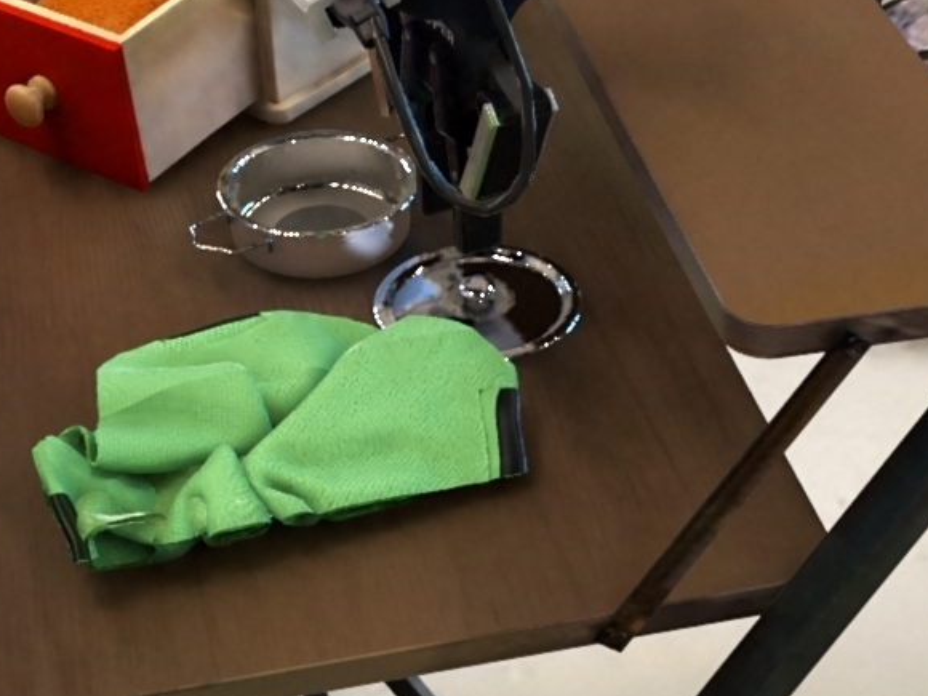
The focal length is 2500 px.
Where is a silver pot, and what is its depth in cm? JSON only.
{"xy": [322, 212], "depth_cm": 126.1}
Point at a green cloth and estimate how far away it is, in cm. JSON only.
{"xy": [351, 389], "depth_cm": 106.6}
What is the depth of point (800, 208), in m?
1.021
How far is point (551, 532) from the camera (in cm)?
104.9
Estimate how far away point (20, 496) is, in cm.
107.3
